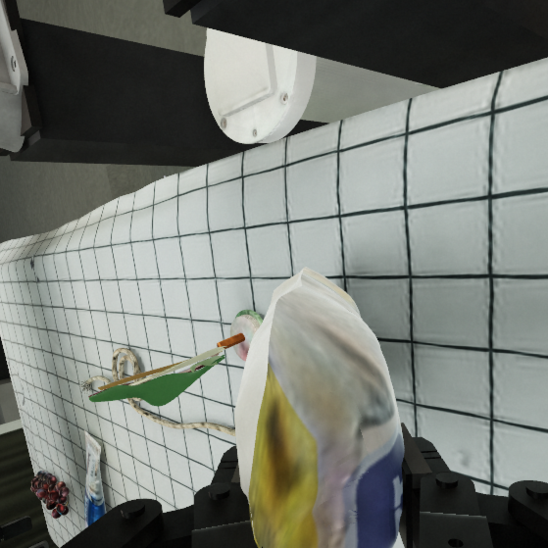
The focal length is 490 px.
### How much space is there between your fingertips and the rope @ (190, 424) (millimetres)?
362 millimetres

